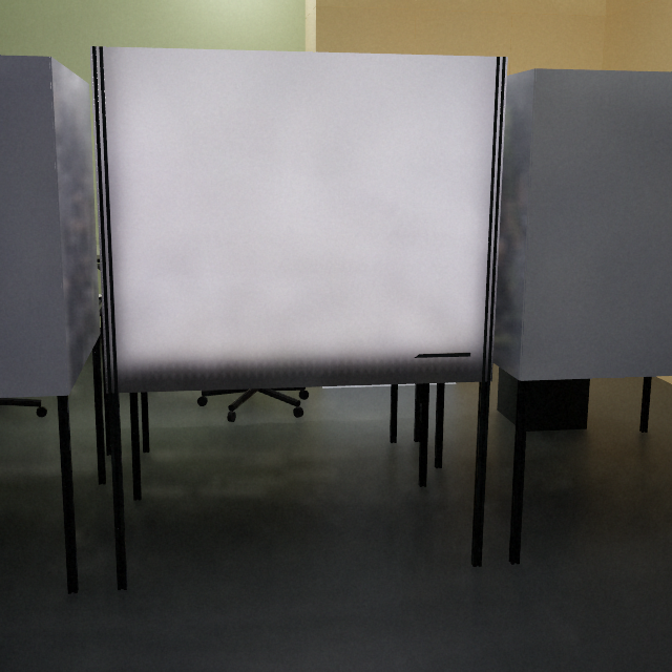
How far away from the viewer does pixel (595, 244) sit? 2.92 m.
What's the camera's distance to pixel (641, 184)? 2.90 m.
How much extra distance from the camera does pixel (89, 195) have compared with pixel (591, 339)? 0.46 m.
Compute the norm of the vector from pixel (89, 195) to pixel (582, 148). 1.83 m.
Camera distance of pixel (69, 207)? 2.86 m.
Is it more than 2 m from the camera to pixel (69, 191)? Yep.
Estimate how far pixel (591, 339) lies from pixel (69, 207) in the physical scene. 1.76 m.
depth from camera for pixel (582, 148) 2.85 m.
